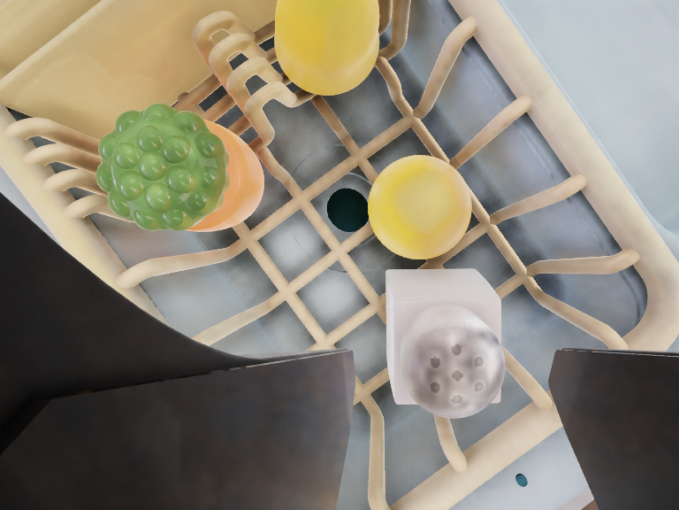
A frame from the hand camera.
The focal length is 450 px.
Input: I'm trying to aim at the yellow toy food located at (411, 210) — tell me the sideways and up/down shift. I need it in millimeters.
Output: 9 mm left, 21 mm up
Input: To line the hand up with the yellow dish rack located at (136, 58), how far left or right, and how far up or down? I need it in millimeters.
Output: 91 mm left, 59 mm up
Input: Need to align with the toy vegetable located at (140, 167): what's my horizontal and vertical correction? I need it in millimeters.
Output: 76 mm left, 40 mm up
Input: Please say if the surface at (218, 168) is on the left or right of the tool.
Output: Left
